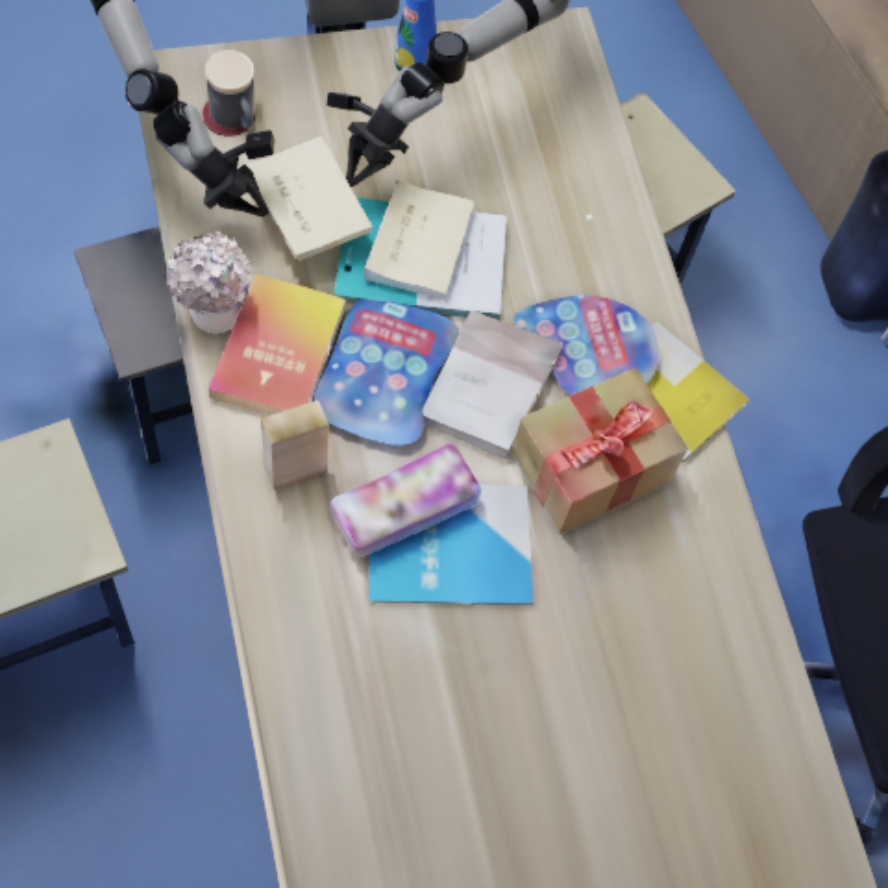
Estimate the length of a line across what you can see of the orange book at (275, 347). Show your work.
Actual size ≈ 15.6 cm
Edges: (231, 331), (323, 365)
Size in the image = √((323 - 231)² + (365 - 331)²) = 98 px
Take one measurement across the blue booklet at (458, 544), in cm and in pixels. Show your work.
Actual size ≈ 21.3 cm
Edges: (390, 544), (530, 544)
Size in the image = 530 - 390 = 140 px
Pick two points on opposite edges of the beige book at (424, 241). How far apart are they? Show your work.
Actual size ≈ 13.6 cm
Edges: (379, 227), (458, 252)
Size in the image = √((458 - 379)² + (252 - 227)²) = 83 px
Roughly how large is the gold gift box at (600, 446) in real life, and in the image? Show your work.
Actual size ≈ 23.9 cm
Edges: (527, 482), (667, 415)
Size in the image = √((667 - 527)² + (482 - 415)²) = 155 px
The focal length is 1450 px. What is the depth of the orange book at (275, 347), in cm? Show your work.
Distance = focal length × actual size / size in the image = 1450 × 15.6 / 98 = 230.8 cm
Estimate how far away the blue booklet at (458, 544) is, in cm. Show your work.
Distance = focal length × actual size / size in the image = 1450 × 21.3 / 140 = 220.6 cm
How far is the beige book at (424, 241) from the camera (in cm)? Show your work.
Distance = focal length × actual size / size in the image = 1450 × 13.6 / 83 = 237.6 cm
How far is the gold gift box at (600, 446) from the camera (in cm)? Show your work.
Distance = focal length × actual size / size in the image = 1450 × 23.9 / 155 = 223.6 cm
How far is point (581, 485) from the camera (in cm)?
213.7
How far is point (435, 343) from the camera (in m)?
2.333
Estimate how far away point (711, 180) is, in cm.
294.5
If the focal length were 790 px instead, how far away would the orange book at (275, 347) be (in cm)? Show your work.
Distance = focal length × actual size / size in the image = 790 × 15.6 / 98 = 125.8 cm
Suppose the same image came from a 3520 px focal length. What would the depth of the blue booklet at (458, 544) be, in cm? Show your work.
Distance = focal length × actual size / size in the image = 3520 × 21.3 / 140 = 535.5 cm
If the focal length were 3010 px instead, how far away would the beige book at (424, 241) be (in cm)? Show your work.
Distance = focal length × actual size / size in the image = 3010 × 13.6 / 83 = 493.2 cm
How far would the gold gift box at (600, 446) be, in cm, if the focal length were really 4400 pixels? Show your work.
Distance = focal length × actual size / size in the image = 4400 × 23.9 / 155 = 678.5 cm
